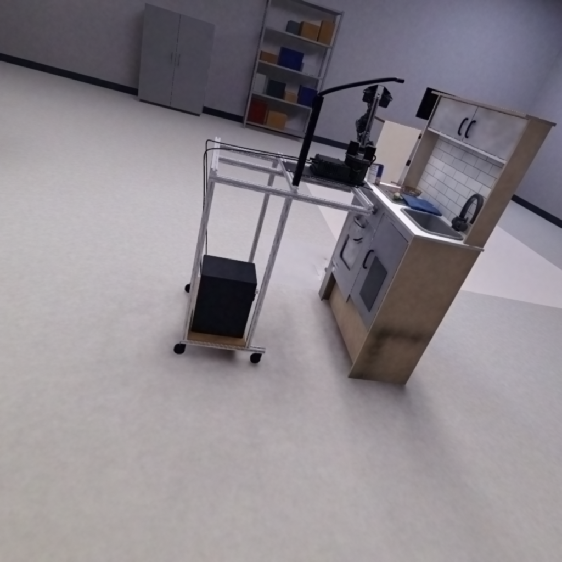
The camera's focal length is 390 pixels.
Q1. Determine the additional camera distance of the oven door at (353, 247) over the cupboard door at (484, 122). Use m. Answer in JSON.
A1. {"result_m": 0.48}

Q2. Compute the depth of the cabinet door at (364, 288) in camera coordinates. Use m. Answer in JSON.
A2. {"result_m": 1.65}

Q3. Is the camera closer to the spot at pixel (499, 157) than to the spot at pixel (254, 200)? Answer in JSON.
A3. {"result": true}

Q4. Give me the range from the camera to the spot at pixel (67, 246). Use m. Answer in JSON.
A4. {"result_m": 1.97}

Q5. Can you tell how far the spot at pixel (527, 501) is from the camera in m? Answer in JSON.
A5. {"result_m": 1.36}

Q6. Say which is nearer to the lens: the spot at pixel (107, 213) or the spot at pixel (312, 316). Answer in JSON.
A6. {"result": "spot at pixel (312, 316)"}

